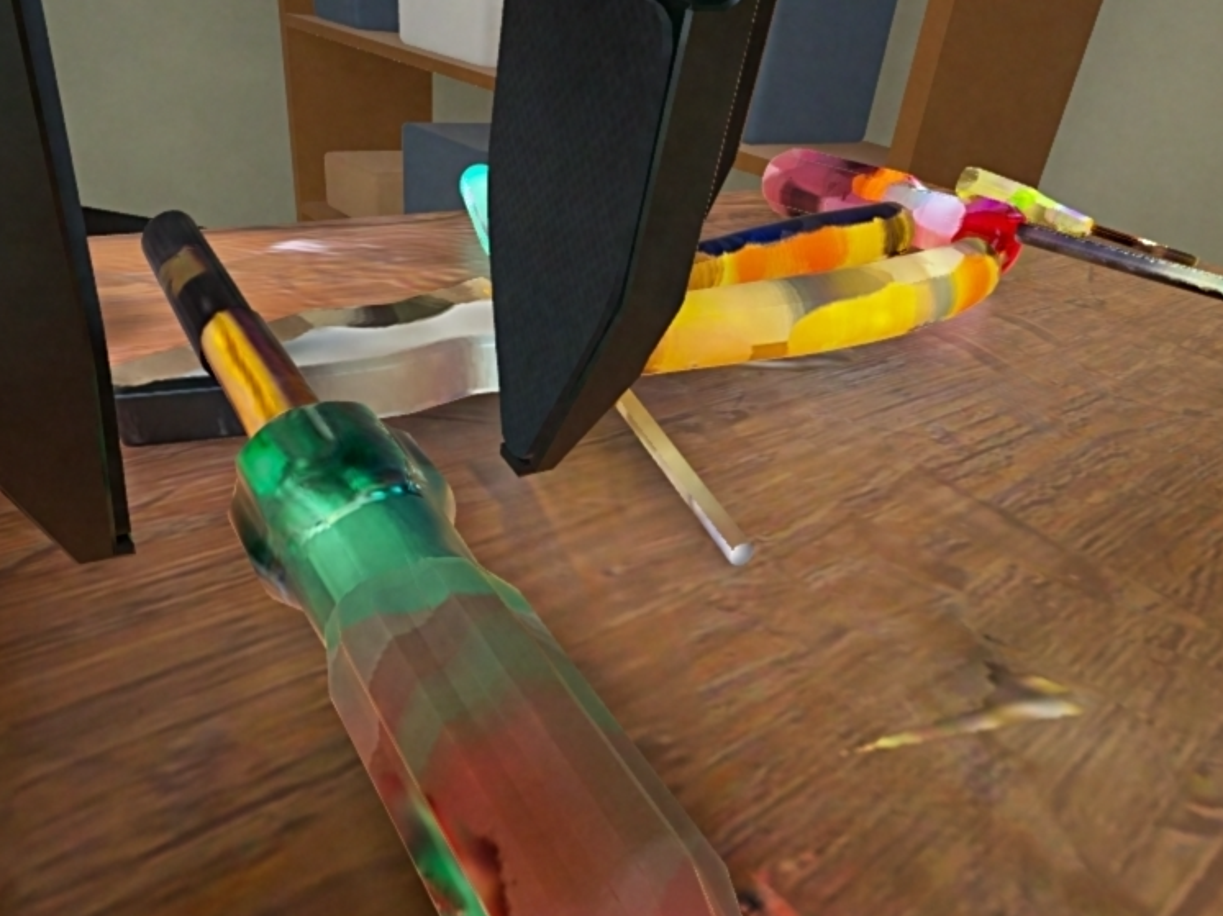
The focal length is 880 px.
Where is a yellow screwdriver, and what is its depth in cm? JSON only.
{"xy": [981, 181], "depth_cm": 43.3}
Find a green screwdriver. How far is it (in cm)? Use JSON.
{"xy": [738, 539], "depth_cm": 13.9}
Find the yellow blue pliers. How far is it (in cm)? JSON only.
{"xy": [772, 295], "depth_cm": 18.4}
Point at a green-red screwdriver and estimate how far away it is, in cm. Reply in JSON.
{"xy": [597, 882], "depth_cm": 6.7}
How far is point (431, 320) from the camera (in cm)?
16.8
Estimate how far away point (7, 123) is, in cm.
4.7
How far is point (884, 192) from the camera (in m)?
0.31
